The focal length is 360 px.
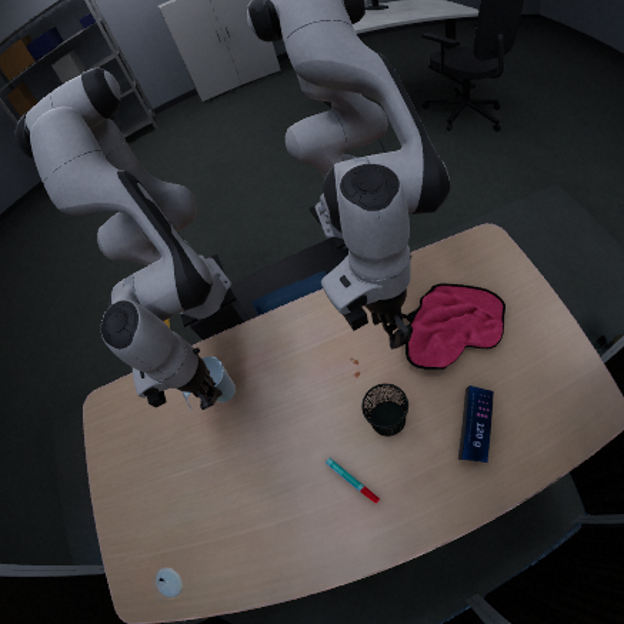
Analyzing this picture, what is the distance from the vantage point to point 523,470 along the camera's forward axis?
0.641 metres

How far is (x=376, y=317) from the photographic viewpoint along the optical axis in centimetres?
67.2

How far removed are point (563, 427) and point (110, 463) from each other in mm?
1154

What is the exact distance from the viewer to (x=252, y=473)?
2.499 feet

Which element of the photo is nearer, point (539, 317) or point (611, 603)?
point (611, 603)

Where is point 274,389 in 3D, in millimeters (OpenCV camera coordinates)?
(-90, 186, 860)

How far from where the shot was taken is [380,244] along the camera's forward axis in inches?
16.63

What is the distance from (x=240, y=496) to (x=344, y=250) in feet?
2.357

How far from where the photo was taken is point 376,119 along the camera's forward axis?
758 millimetres

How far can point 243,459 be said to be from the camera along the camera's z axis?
783 mm

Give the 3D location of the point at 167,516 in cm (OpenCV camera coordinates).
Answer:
(-35.0, 49.2, 73.5)

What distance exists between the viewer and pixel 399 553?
613 millimetres

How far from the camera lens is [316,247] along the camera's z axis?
171.2 cm

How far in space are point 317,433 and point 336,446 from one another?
0.171ft

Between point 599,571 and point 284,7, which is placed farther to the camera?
point 599,571

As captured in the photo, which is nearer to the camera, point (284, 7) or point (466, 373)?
point (284, 7)

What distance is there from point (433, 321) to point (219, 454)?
0.607 metres
